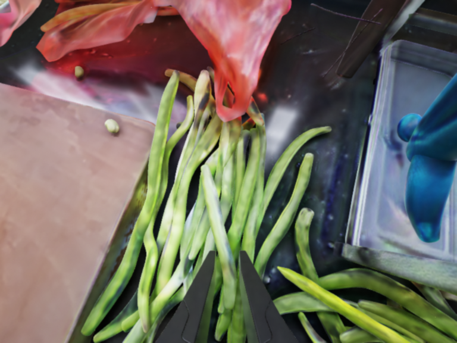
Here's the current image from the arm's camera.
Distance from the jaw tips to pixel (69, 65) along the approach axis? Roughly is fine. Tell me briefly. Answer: The approach depth from the fingertips to pixel (69, 65) is about 14 centimeters.
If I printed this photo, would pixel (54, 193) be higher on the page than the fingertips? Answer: Yes.
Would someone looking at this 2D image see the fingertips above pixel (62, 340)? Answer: Yes.
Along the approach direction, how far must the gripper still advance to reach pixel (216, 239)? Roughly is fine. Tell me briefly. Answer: Along where the gripper points, the separation between its tips and pixel (216, 239) is 1 centimeter.
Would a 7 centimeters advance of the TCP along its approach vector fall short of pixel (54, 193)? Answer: no
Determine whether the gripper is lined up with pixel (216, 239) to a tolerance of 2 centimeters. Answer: yes
